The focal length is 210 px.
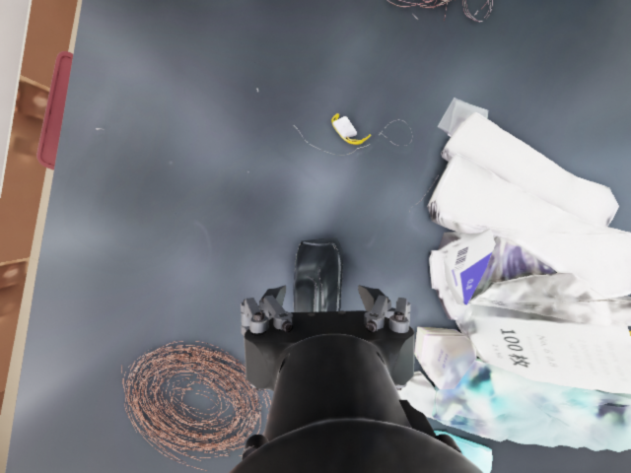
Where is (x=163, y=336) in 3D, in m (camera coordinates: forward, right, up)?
(0.276, -0.203, -0.134)

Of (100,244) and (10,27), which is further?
(10,27)

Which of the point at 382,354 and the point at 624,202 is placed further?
the point at 624,202

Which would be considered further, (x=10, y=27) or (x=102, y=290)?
(x=10, y=27)

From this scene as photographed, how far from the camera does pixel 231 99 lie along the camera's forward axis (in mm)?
233

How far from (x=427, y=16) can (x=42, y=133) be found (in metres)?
0.834

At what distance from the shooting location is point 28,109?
0.840m

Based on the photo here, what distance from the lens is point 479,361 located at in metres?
0.264

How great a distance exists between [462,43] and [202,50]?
28.5 cm

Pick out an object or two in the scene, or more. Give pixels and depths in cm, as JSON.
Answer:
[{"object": "crumpled clear wrap", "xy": [525, 294], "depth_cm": 24.2}, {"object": "long white packet", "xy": [483, 193], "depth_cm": 22.8}, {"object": "clear plastic sleeve", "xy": [455, 121], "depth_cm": 23.7}, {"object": "black case", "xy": [315, 289], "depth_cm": 24.2}, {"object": "large printed packet", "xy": [571, 357], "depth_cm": 26.2}, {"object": "white plastic packaging", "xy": [445, 300], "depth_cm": 26.2}]

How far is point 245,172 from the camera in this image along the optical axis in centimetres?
24.5

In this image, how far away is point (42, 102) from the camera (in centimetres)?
87.3

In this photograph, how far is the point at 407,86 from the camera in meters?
0.233

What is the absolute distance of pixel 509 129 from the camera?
0.241m

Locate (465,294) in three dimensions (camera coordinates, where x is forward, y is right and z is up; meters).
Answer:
(0.241, 0.175, -0.067)

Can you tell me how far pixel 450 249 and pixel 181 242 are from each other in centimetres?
33.0

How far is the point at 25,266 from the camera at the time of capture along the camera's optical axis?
1.019 m

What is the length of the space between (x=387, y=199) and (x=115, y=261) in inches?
13.68
